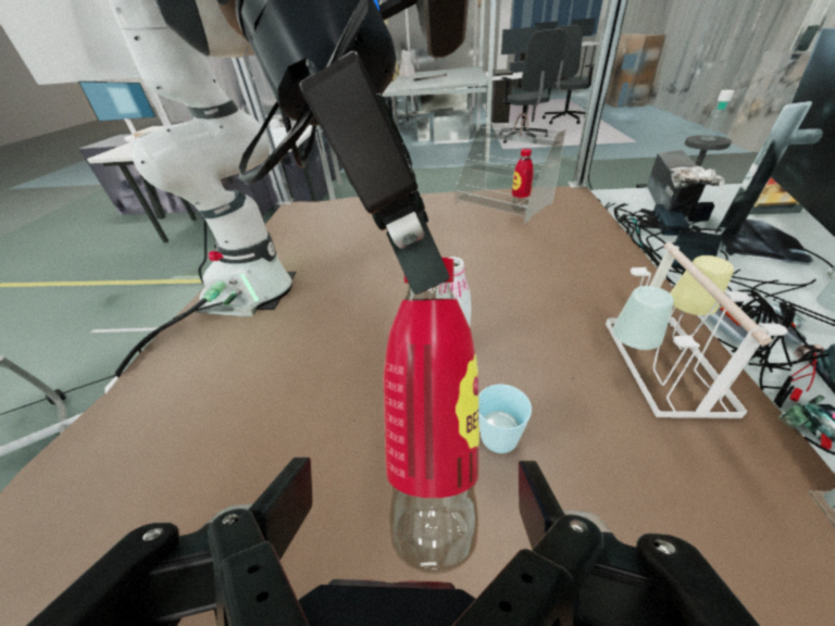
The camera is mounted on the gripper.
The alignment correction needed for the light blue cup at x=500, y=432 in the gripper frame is 0.094 metres to the right and 0.118 metres down.
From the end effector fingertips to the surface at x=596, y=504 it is 0.436 metres.
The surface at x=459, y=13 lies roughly 0.265 metres from the fingertips.
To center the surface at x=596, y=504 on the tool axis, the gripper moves 0.220 metres to the right and 0.211 metres down.
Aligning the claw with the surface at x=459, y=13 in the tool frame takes 0.022 metres to the right and 0.251 metres up.
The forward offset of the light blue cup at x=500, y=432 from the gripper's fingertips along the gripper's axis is 0.322 metres.
